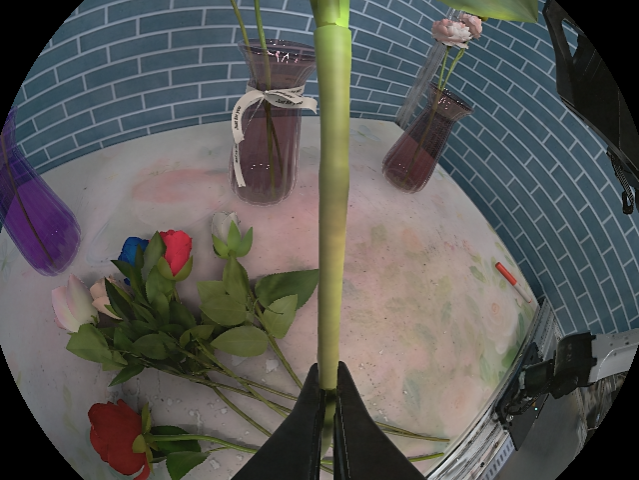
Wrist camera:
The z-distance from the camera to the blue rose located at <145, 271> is 19.2 centimetres.
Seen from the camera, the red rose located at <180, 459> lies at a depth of 10.3 centimetres.
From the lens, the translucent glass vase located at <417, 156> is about 37.0 centimetres away.
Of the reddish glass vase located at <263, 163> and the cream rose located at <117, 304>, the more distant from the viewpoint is the reddish glass vase.
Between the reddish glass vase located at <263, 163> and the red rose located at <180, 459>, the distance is 31.8 centimetres.
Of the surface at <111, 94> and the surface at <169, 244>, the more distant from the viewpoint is the surface at <111, 94>.
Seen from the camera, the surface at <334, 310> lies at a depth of 5.8 centimetres.
